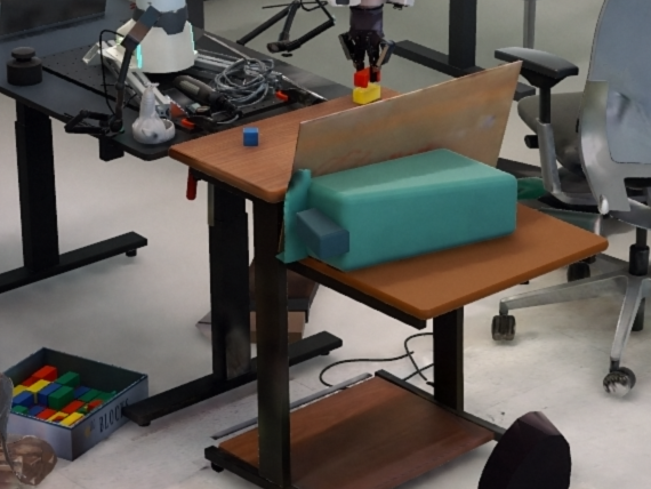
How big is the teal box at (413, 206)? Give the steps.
Actual span ≈ 48.2 cm
Edge pixels: (284, 226), (517, 191)
Span in the image = √((517 − 284)² + (226 − 191)²) = 236 px
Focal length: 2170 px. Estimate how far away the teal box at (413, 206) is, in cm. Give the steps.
Depth = focal length × actual span / span in the image = 2170 × 48.2 / 236 = 443.2 cm
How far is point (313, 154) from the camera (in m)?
4.27
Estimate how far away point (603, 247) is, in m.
4.44
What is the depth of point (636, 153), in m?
5.00
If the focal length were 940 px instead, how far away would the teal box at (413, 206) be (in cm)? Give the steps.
Depth = focal length × actual span / span in the image = 940 × 48.2 / 236 = 192.0 cm
